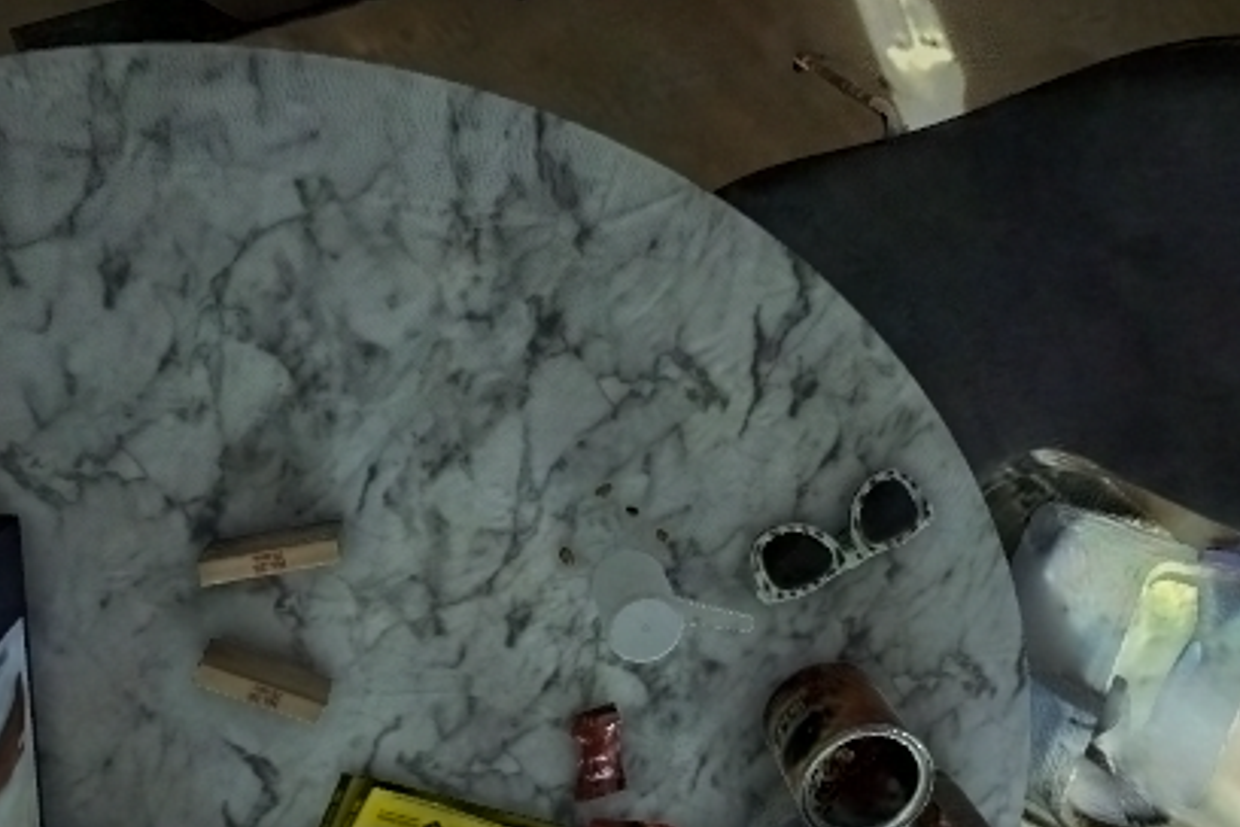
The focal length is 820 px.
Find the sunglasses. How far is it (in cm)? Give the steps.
Pixel: (782, 570)
Opposite edges: (753, 579), (920, 491)
Apparent size = sqrt((920 - 753)**2 + (579 - 491)**2) = 189 px
Actual size ~ 11.6 cm
Depth = focal length * actual size / apparent size = 820 * 11.6 / 189 = 50.3 cm
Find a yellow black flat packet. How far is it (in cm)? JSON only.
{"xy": [344, 788], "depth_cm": 51.3}
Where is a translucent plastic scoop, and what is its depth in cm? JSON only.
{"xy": [648, 597], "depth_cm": 45.2}
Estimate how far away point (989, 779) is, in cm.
58.2
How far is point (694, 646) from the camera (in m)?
0.521
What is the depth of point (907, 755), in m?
0.518
